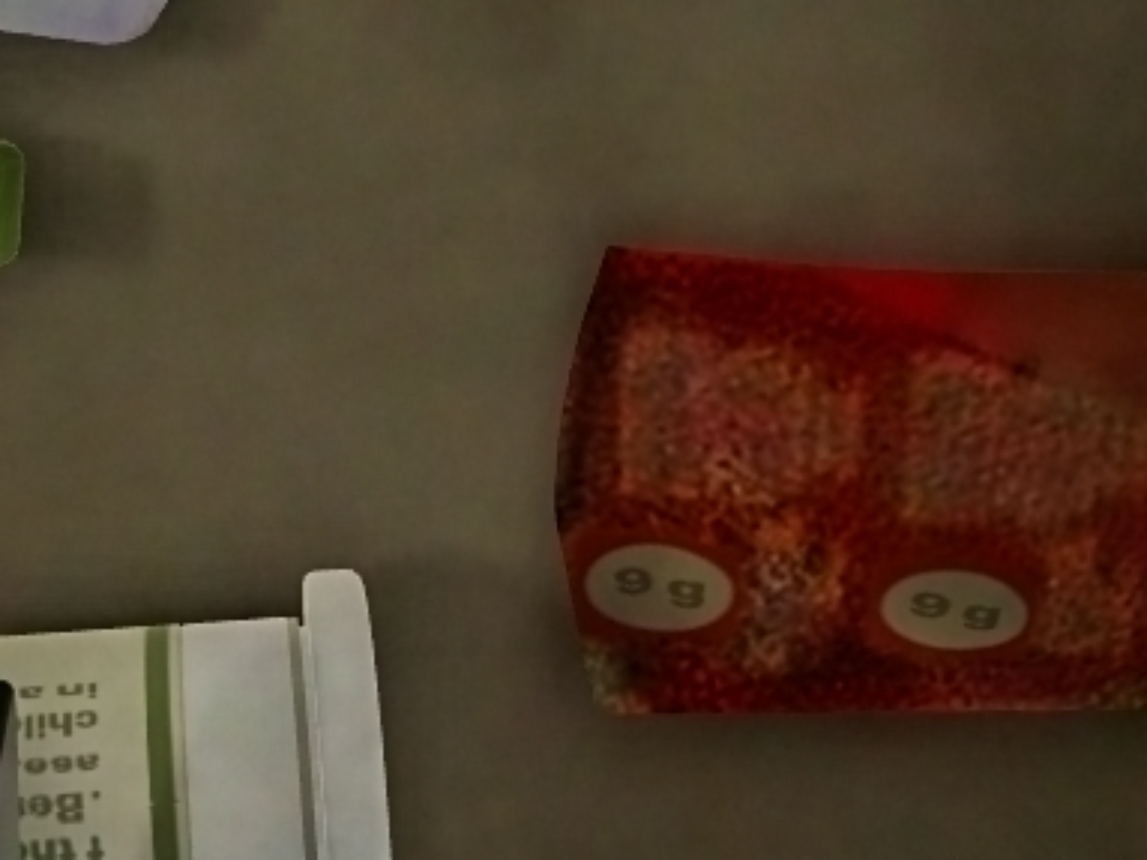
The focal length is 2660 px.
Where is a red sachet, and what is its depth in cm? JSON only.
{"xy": [959, 427], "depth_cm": 20.6}
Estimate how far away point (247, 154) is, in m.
0.200
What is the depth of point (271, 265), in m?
0.203
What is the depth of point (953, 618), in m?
0.210
